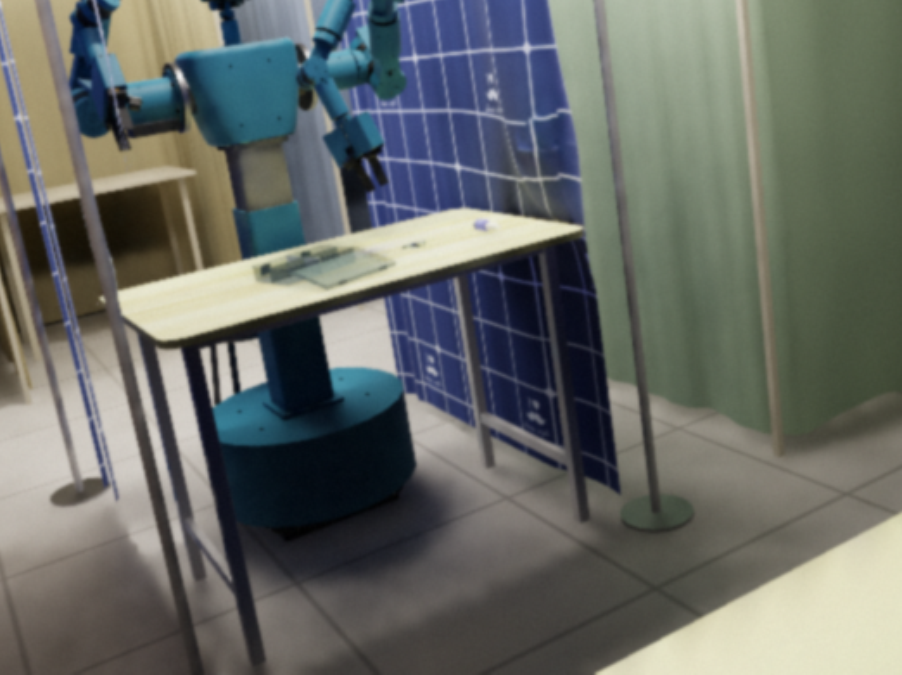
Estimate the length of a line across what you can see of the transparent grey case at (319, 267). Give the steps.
Physical span ≈ 31.2 cm
Opposite edges: (252, 267), (386, 267)
Span in pixels = 386 − 252 = 134 px
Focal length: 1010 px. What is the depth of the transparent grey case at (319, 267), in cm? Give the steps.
Depth = focal length × physical span ÷ span in pixels = 1010 × 31.2 ÷ 134 = 235.2 cm
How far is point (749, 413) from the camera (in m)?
2.797
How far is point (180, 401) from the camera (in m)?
3.892
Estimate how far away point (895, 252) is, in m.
2.807
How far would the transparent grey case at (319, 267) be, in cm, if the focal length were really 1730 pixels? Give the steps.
Depth = focal length × physical span ÷ span in pixels = 1730 × 31.2 ÷ 134 = 402.8 cm
